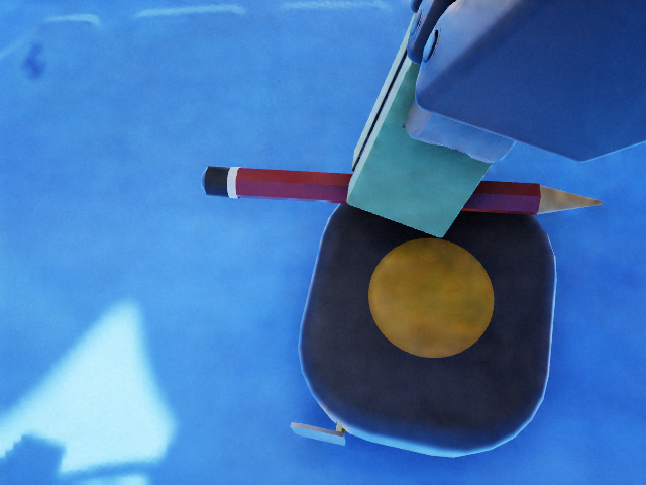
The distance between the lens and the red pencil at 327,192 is fourteen centimetres.
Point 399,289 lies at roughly fourteen centimetres from the camera.
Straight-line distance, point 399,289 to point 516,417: four centimetres.
